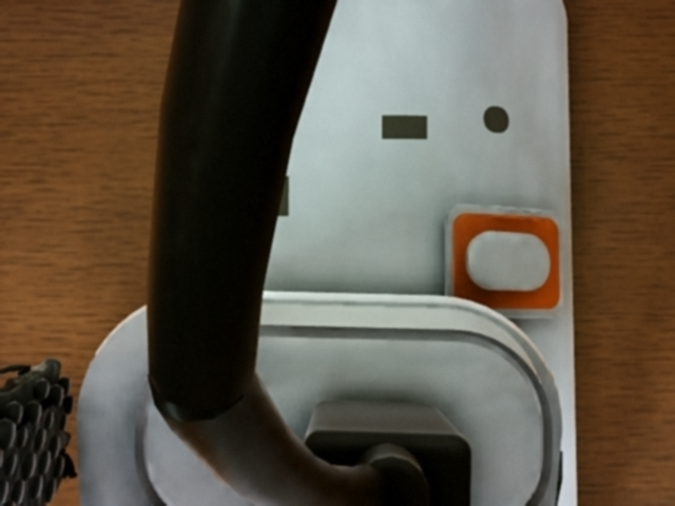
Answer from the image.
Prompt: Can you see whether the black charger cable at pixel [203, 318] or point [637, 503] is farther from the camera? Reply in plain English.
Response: Point [637, 503] sits farther back.

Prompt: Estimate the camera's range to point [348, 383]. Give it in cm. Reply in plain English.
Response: About 8.7 cm from the camera.

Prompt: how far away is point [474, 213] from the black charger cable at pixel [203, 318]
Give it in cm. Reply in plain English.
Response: 9.7 cm or so.

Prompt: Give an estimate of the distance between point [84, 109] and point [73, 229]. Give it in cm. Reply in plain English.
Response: I'd say 2.4 cm.

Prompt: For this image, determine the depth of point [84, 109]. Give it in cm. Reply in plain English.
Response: 15.1 cm, roughly.

